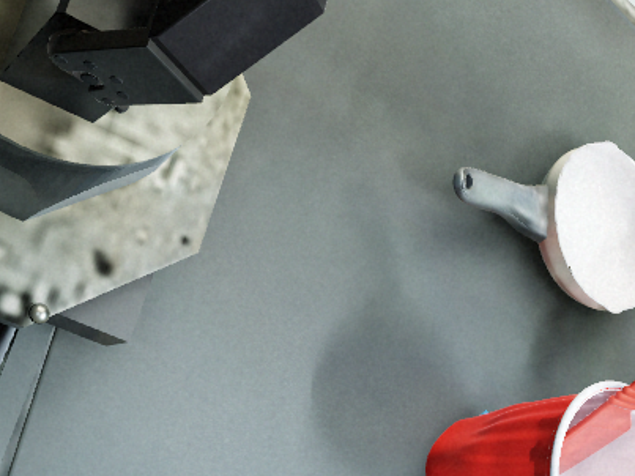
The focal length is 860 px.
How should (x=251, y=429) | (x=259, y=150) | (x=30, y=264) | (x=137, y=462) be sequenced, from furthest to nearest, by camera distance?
(x=259, y=150), (x=251, y=429), (x=137, y=462), (x=30, y=264)

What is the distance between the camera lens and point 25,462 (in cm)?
37.4

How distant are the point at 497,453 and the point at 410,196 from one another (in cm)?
16.4

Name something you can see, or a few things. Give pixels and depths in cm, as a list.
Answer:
- white pan (610, 229): 63.2 cm
- red utensil (590, 427): 44.9 cm

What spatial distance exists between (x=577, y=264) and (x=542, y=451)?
0.22 m

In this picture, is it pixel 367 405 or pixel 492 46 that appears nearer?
pixel 367 405

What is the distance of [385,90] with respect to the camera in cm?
53.1

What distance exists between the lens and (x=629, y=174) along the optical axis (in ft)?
2.04

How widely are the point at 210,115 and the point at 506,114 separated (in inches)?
12.79

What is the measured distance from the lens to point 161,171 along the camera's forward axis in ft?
1.26

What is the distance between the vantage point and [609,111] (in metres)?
0.66

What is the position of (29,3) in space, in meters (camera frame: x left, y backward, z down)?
(0.092, -0.275, -0.075)

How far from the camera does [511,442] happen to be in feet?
1.45

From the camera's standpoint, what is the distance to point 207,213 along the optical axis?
0.39m

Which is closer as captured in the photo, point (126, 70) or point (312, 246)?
point (126, 70)

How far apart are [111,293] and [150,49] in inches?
6.62

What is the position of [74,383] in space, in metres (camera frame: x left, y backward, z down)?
(0.111, -0.392, 0.067)

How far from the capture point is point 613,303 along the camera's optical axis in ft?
1.97
